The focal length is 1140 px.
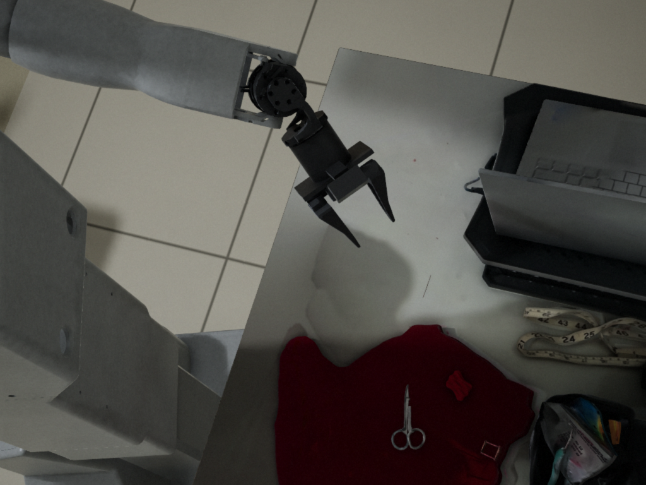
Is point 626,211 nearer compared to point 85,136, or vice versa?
point 626,211

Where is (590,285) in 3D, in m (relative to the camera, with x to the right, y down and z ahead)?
(0.340, 0.055, 1.450)

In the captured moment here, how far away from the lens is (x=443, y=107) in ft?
5.510

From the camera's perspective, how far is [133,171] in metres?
2.620

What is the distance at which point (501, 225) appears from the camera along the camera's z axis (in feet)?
4.785

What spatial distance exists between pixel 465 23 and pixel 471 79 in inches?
36.44

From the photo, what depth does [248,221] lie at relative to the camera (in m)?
2.516

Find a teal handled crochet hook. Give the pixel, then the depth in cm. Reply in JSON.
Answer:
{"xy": [554, 479], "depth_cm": 139.7}

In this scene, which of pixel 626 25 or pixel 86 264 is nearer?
pixel 86 264

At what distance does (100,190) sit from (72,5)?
1323mm

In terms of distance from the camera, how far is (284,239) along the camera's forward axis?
1661 millimetres

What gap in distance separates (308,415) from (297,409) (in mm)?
21

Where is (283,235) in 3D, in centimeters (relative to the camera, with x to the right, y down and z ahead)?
(-5.8, -1.1, 166.4)

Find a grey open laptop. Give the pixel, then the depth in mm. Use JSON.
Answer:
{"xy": [581, 194], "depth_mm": 1248}

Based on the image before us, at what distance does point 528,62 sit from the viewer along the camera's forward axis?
250.5cm

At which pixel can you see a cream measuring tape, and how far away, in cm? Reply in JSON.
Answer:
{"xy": [586, 328], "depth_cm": 152.2}

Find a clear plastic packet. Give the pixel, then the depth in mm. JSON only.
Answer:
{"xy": [584, 458], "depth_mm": 1373}

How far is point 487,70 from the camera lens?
8.264 feet

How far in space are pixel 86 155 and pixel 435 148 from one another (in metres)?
1.234

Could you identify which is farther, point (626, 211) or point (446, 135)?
point (446, 135)

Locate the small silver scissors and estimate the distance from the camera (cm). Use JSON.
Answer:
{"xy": [407, 415], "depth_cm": 152.0}

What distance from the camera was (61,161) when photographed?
2669 mm
